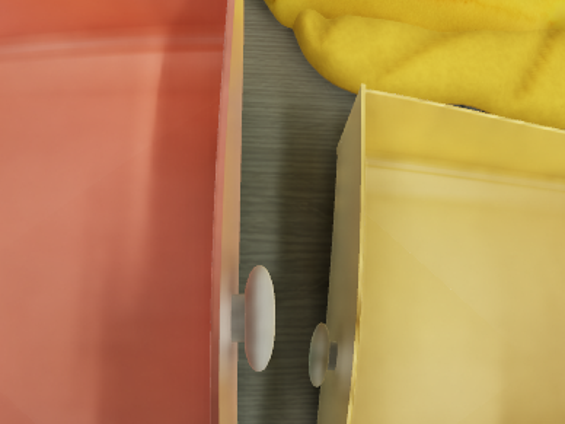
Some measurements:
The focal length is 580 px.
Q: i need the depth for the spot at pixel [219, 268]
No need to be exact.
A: 10 cm
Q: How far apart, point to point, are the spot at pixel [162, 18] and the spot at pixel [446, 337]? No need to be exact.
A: 18 cm
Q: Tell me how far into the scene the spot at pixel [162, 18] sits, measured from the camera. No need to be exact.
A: 17 cm
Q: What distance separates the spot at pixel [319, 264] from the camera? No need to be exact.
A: 25 cm
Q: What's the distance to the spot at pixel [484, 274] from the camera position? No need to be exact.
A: 25 cm
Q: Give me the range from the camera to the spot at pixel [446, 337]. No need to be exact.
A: 25 cm
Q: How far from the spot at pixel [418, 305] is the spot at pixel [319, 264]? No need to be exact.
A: 5 cm
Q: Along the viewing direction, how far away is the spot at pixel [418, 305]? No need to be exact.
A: 25 cm
